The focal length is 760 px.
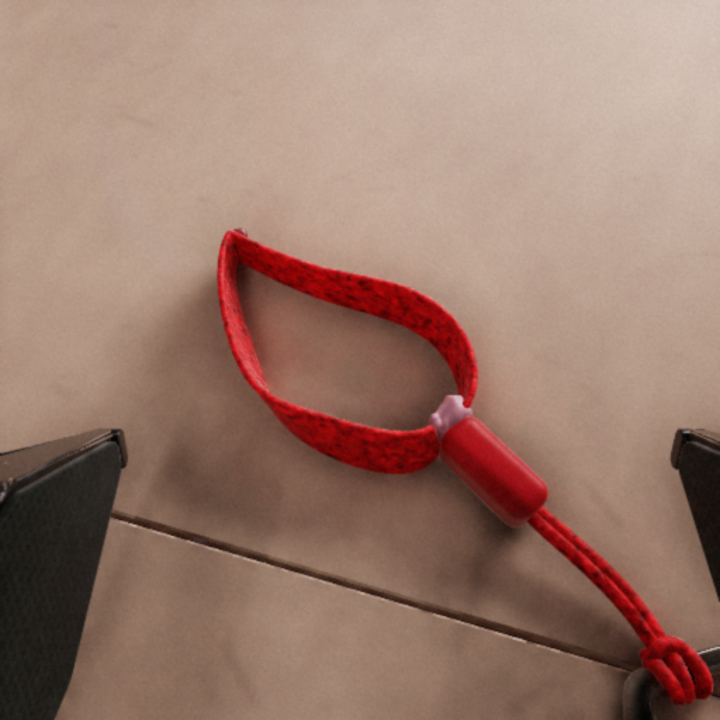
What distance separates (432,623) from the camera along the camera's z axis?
0.108 m

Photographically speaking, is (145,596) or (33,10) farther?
(33,10)

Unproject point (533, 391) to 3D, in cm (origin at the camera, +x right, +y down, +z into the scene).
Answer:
(2.9, 0.5, 12.6)

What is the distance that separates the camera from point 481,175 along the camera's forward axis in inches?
5.88

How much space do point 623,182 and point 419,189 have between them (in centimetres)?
4.0

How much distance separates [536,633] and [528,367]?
0.043 metres

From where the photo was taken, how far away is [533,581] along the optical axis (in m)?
0.111

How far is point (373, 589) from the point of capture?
4.37 inches

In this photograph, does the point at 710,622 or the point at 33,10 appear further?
the point at 33,10

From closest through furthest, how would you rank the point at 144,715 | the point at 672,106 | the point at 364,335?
the point at 144,715, the point at 364,335, the point at 672,106

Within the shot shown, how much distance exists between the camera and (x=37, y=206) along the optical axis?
0.480ft

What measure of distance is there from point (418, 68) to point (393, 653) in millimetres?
119

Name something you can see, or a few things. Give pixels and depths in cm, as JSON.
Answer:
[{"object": "red keychain", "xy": [468, 435], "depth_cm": 11.3}]

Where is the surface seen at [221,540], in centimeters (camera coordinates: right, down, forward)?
(-2.1, 2.7, 11.4)

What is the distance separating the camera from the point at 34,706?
78mm

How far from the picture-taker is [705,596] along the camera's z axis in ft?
0.360

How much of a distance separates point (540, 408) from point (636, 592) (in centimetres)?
3.1

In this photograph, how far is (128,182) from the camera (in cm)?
14.9
